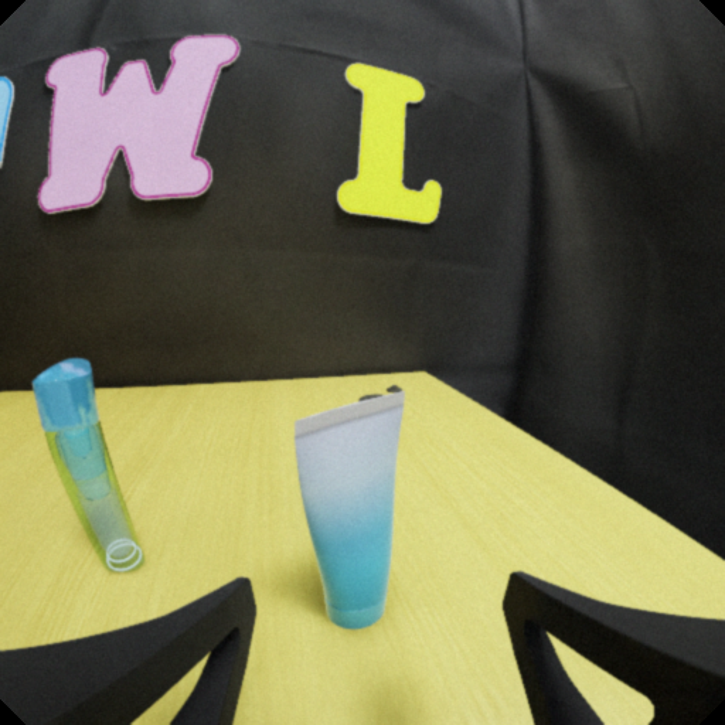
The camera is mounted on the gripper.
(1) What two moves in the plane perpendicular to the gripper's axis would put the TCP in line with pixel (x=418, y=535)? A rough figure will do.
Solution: 4 centimetres to the right / 8 centimetres down
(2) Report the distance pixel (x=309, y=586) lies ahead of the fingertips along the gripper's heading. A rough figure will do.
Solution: 9 centimetres
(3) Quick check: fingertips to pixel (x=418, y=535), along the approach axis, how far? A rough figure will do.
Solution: 14 centimetres
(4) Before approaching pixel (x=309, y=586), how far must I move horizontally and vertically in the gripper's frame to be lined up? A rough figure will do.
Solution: 4 centimetres to the left / 8 centimetres down
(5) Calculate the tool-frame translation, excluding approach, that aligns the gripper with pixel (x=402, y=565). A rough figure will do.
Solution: 2 centimetres to the right / 8 centimetres down
